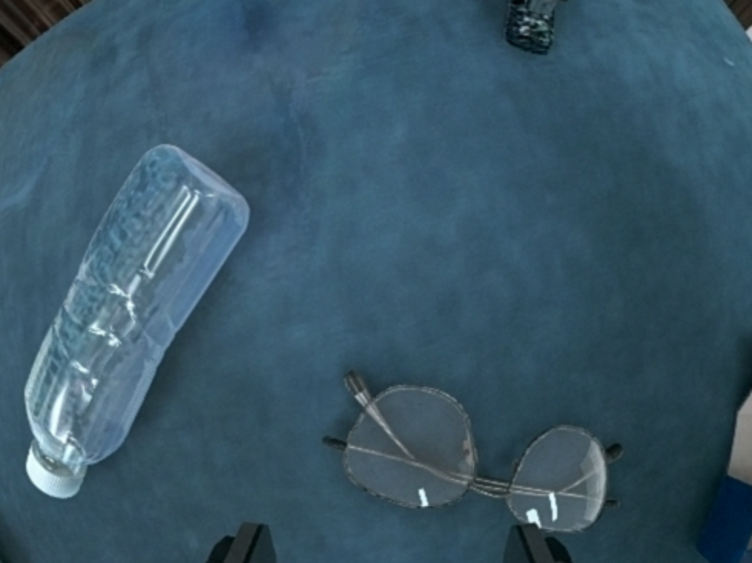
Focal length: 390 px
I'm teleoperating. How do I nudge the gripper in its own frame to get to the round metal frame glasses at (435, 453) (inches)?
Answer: 0.7 in to the right, 0.2 in up, 1.8 in forward
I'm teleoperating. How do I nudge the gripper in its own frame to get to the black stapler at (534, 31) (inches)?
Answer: 3.2 in to the right, 8.0 in up, 4.6 in forward
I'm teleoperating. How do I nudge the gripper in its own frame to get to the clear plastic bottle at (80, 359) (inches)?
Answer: 4.7 in to the left, 1.8 in up, 1.0 in forward
